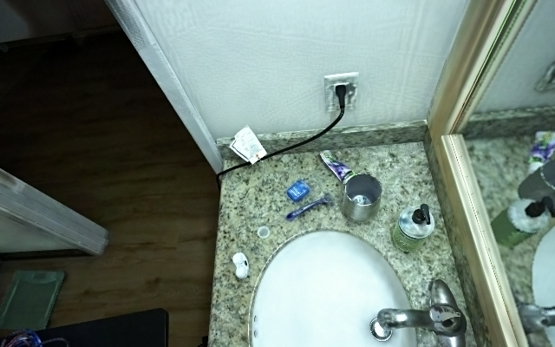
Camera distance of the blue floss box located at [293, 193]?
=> 85.7 cm
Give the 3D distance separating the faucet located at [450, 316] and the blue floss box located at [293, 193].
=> 42.9 cm
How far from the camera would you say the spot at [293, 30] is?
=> 61.3 cm
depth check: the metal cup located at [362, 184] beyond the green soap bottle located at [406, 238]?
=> yes
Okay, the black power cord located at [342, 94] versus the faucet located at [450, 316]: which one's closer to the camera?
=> the faucet
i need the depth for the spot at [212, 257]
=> 172.1 cm
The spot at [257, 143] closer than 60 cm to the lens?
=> no
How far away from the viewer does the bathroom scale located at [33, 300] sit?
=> 172.7 cm
